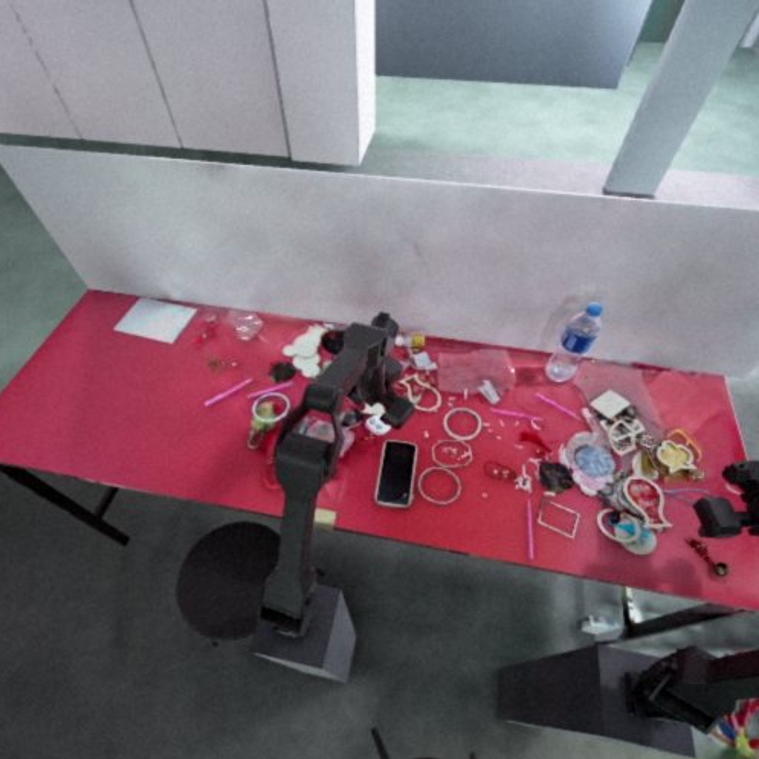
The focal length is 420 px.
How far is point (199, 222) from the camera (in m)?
1.017
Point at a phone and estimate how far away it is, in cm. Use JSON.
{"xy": [397, 463], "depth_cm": 94.5}
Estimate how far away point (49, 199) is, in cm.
105.2
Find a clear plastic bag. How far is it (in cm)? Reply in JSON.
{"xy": [487, 364], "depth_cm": 109.4}
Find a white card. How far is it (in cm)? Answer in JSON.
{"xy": [151, 324], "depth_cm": 121.2}
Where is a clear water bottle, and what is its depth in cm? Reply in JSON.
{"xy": [576, 344], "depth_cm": 94.5}
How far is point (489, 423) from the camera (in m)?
1.008
